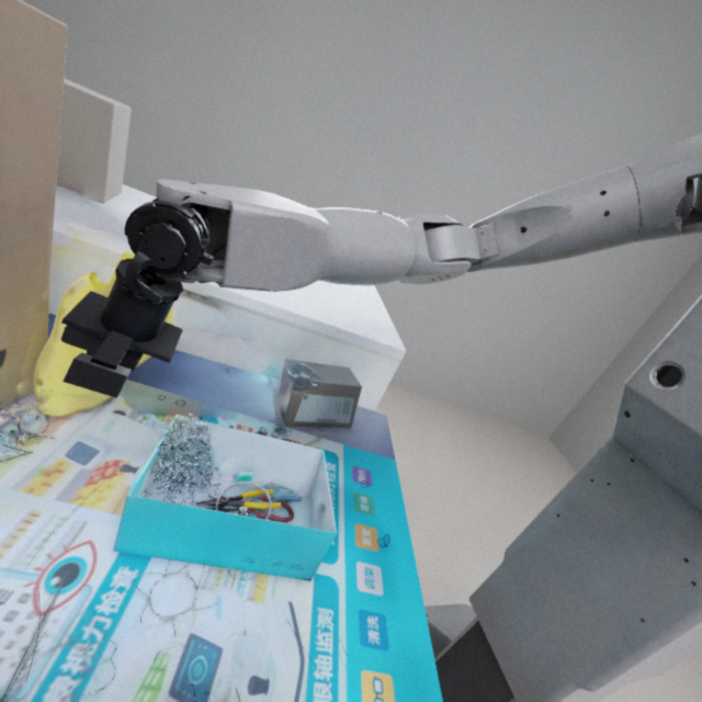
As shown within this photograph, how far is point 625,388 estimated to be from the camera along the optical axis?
0.427 metres

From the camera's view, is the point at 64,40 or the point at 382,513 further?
the point at 382,513

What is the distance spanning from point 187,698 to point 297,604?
15.7cm

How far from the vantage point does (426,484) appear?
6.525 ft

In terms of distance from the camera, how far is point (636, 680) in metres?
0.466

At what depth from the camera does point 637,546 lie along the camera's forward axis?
427 millimetres

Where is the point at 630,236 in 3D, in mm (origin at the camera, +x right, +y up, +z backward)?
(407, 167, -513)

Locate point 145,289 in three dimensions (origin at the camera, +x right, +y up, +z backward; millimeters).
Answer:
(-196, 59, -335)

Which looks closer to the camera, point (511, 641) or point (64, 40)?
point (64, 40)

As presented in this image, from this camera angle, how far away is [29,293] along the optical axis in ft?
1.747

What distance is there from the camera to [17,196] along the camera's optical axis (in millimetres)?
458

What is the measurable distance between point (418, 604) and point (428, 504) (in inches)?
54.63

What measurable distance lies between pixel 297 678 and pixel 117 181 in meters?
1.301

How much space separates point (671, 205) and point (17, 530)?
94.6 cm

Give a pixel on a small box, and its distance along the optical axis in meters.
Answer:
[327, 402], 0.829 meters

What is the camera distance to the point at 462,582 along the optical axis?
5.003ft

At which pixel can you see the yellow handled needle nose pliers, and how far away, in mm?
(233, 500), 572 mm

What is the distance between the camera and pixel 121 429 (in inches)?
24.65

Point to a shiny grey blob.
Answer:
(303, 376)

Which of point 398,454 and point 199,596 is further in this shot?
point 398,454
